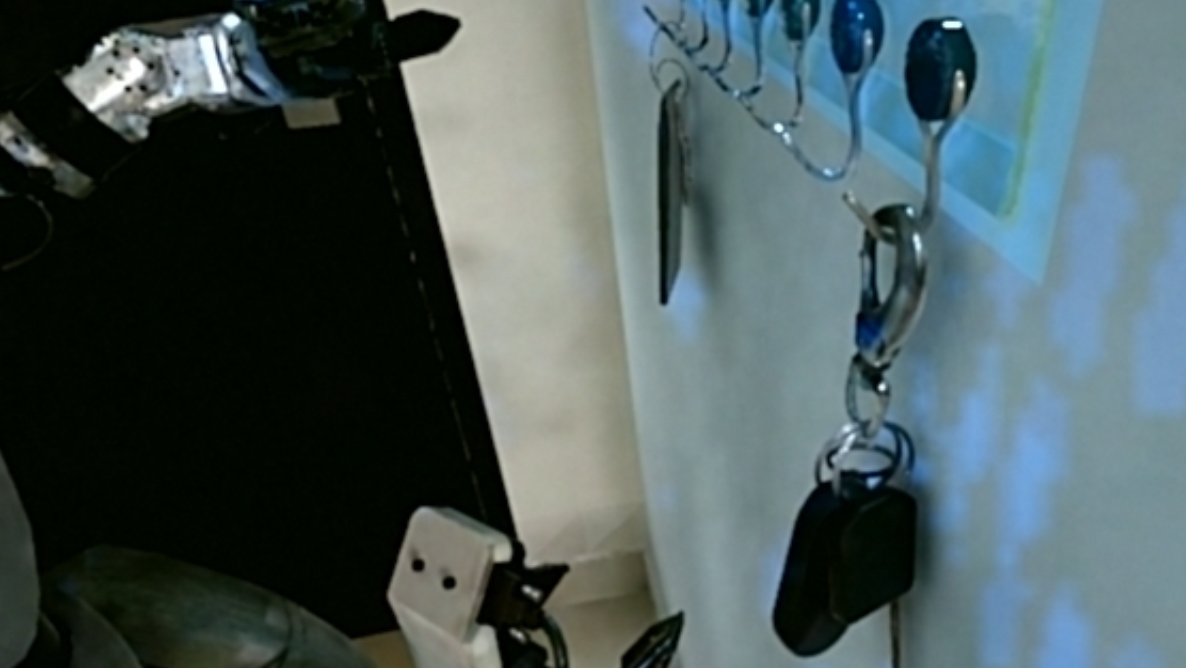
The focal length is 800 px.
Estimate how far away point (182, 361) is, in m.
1.036
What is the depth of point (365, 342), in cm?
107.9
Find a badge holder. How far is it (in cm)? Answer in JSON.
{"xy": [666, 199], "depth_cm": 40.4}
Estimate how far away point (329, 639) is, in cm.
70.9
